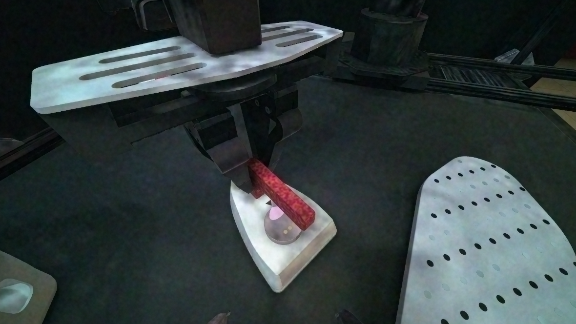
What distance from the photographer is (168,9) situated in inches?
4.03

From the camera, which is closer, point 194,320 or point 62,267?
point 194,320

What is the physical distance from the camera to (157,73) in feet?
0.249

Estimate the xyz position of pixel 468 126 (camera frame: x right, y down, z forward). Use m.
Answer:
(0.298, -0.058, 0.317)

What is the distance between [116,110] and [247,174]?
3.16 inches

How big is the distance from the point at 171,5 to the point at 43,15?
0.316 meters

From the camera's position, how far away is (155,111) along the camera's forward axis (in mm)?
81

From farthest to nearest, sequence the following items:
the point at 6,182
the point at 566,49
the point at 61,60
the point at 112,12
the point at 566,49 → the point at 61,60 → the point at 6,182 → the point at 112,12

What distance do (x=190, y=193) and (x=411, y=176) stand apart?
10.66 inches

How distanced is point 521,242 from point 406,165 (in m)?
0.120

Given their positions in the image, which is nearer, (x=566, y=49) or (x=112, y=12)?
(x=112, y=12)

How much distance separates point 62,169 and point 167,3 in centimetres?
28.0

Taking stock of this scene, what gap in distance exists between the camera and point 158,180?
23.3 cm

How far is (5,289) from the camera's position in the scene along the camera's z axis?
15.1cm

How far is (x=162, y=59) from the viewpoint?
0.087 metres

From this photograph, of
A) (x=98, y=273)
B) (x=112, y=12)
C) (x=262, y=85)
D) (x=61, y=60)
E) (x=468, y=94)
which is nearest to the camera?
(x=262, y=85)

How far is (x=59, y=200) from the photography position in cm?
21.3

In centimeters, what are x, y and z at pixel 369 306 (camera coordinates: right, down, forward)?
(6.4, 11.5, 15.2)

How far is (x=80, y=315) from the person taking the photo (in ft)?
0.477

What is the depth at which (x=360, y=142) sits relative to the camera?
286 mm

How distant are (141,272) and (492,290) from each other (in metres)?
0.273

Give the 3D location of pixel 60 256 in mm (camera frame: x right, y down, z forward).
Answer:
(-207, 86, 174)

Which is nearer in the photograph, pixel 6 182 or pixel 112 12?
pixel 112 12
